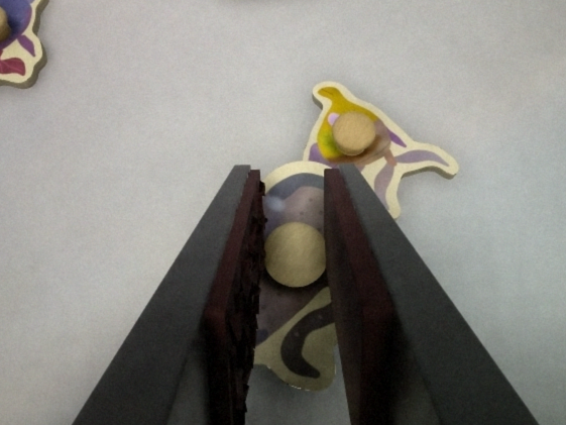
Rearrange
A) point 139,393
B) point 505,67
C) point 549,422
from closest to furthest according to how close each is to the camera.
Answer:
point 139,393 → point 549,422 → point 505,67

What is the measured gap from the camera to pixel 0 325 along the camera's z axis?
13.4 cm

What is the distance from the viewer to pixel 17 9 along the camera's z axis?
0.17 metres

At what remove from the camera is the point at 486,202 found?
0.14 m

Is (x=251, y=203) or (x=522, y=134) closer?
(x=251, y=203)

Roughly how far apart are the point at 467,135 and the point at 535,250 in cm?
4.2

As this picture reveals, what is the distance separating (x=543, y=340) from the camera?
12.9 cm

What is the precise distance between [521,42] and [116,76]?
0.492 ft

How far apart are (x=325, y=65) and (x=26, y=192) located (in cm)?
11.0

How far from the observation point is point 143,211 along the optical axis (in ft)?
0.48

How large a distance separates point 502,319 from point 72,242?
12.8 centimetres

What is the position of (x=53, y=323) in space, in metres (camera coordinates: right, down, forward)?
(-0.065, 0.031, 0.134)

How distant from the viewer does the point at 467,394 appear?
33mm

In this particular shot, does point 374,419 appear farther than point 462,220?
No

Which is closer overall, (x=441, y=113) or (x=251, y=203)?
(x=251, y=203)

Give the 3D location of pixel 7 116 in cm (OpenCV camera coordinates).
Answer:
(-9.6, -3.4, 16.1)

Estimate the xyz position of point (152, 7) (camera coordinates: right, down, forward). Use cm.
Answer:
(-5.1, -8.1, 17.9)

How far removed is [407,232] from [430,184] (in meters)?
0.02

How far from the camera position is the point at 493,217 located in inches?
5.61

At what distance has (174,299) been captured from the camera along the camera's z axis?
1.83 inches

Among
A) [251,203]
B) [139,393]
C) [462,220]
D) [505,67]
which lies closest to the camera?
[139,393]

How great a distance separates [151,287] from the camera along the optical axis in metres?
0.14

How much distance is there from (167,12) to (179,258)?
152 millimetres
